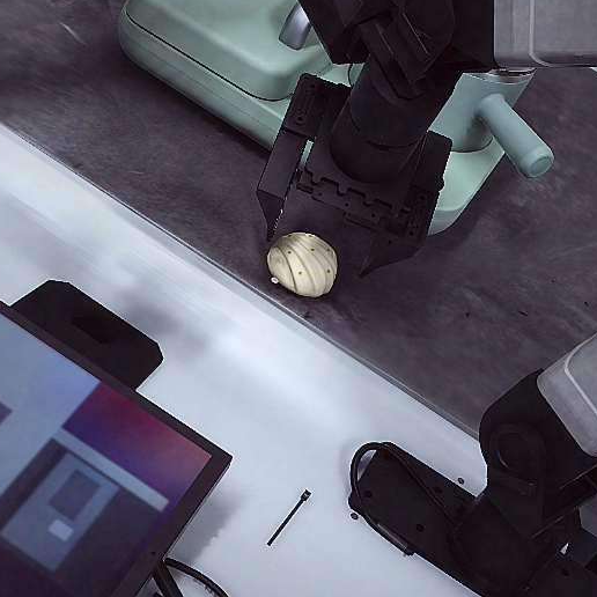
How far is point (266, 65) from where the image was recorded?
0.898 meters

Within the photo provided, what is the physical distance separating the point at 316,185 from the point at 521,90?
321mm

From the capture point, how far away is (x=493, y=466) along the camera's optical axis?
2.091ft

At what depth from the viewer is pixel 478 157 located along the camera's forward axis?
0.989 m

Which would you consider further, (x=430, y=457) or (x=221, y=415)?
(x=430, y=457)

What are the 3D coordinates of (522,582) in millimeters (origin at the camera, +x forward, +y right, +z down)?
(681, 143, 182)

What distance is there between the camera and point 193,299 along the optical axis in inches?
30.84

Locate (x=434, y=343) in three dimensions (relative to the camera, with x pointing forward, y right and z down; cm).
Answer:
(85.7, 11.0, 3.6)

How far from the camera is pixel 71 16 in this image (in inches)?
39.57

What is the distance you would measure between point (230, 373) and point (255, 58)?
302 millimetres

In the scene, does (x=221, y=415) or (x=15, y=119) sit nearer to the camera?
(x=221, y=415)

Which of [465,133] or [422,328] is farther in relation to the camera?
[465,133]

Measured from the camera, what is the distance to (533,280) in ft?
3.218

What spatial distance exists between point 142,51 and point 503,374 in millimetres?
422

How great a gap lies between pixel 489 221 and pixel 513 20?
1.542 feet

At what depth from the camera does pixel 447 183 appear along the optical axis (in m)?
0.933

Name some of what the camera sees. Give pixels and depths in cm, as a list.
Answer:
- cream twisted bun (297, 266): 81.7 cm

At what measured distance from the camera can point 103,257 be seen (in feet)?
2.544
